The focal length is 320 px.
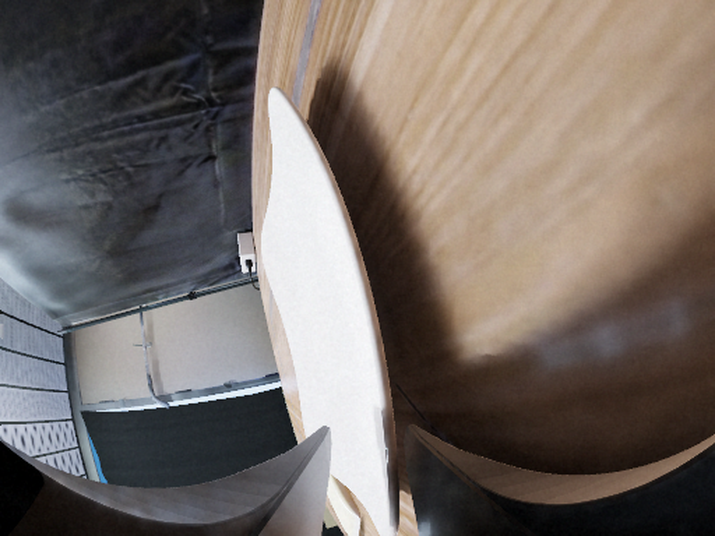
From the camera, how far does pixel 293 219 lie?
7.98 inches

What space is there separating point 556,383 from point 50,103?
2.033ft

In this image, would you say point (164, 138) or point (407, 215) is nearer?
point (407, 215)

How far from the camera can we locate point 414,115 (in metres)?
0.078

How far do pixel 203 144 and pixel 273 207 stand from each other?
0.394 m

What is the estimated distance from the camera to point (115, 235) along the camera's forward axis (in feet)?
2.001

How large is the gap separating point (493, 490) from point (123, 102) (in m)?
0.570

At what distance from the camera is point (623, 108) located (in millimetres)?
29

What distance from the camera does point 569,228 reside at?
43 millimetres

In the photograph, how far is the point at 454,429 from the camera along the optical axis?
0.083 m

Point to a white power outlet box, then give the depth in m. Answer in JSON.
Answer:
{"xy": [247, 254], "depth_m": 0.845}

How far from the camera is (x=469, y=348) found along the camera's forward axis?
73 mm

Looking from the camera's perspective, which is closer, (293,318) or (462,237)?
(462,237)

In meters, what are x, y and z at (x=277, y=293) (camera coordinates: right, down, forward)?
(-0.073, 0.023, 0.278)

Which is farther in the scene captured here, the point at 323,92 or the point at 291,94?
the point at 291,94

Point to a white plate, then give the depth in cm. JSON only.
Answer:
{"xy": [341, 339], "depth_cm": 15.6}

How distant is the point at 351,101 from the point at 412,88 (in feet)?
0.147

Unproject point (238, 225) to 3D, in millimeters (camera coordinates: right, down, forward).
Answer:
(-332, -118, 828)

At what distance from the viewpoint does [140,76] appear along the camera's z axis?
32.2 centimetres
